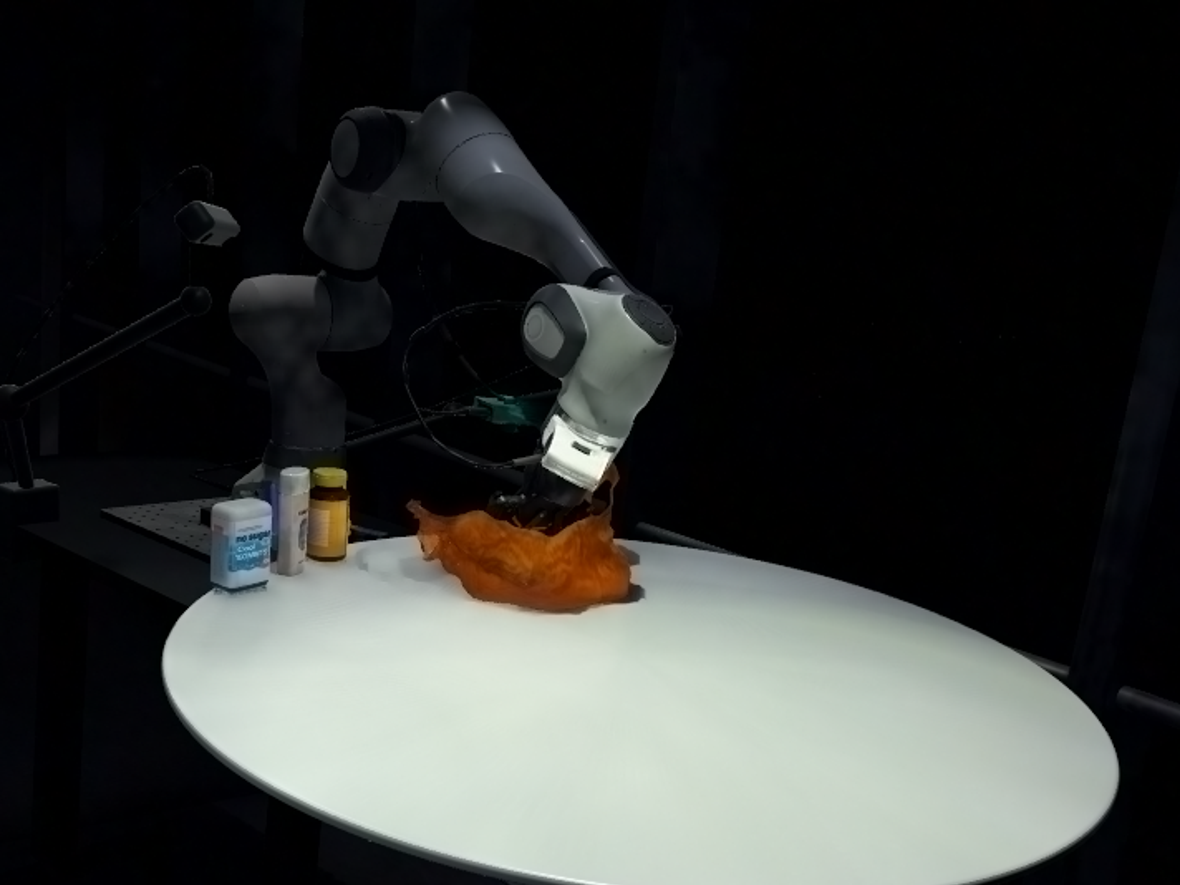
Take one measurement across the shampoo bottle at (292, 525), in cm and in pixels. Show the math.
True size ~ 9.4 cm
Opposite edges: (291, 576), (294, 495)
Apparent size = sqrt((294 - 291)**2 + (576 - 495)**2) = 81 px
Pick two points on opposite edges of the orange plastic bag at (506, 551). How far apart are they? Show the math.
True size ~ 20.1 cm
Opposite edges: (440, 563), (612, 532)
Apparent size = sqrt((612 - 440)**2 + (563 - 532)**2) = 175 px
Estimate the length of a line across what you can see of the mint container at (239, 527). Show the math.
True size ~ 10.0 cm
Opposite edges: (241, 499), (241, 591)
Apparent size = 591 - 499 = 92 px
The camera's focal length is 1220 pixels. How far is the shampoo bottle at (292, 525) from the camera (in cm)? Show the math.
Depth = focal length * true size / apparent size = 1220 * 9.4 / 81 = 141.6 cm
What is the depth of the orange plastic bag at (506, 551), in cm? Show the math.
Depth = focal length * true size / apparent size = 1220 * 20.1 / 175 = 140.1 cm
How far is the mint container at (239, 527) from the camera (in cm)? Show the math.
Depth = focal length * true size / apparent size = 1220 * 10.0 / 92 = 132.6 cm
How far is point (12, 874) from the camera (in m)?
2.369
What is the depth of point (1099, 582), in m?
1.695
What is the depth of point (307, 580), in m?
1.383
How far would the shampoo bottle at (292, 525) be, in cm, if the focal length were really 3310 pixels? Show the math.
Depth = focal length * true size / apparent size = 3310 * 9.4 / 81 = 384.1 cm
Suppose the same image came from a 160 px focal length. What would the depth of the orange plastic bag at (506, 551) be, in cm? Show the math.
Depth = focal length * true size / apparent size = 160 * 20.1 / 175 = 18.4 cm
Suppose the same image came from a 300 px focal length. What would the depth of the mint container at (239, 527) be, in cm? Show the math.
Depth = focal length * true size / apparent size = 300 * 10.0 / 92 = 32.6 cm
